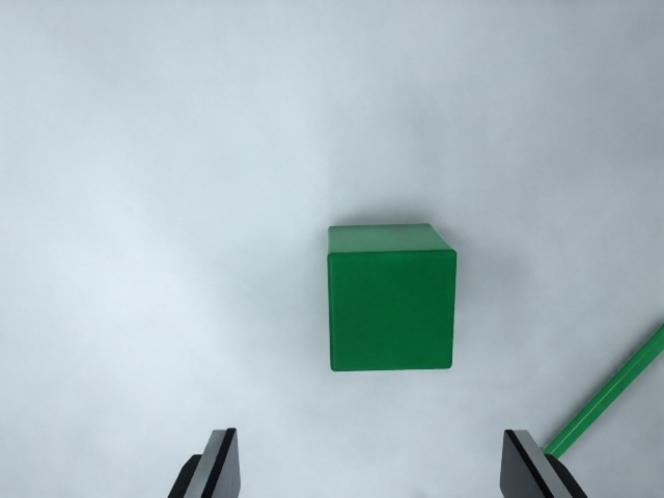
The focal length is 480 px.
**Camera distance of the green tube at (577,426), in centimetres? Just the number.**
25.0

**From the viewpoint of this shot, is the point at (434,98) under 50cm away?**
Yes

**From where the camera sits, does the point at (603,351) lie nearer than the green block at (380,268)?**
No

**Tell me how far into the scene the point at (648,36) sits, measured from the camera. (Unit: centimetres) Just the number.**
20.7

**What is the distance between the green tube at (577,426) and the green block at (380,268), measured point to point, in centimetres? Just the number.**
15.5

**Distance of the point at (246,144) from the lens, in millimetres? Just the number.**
218

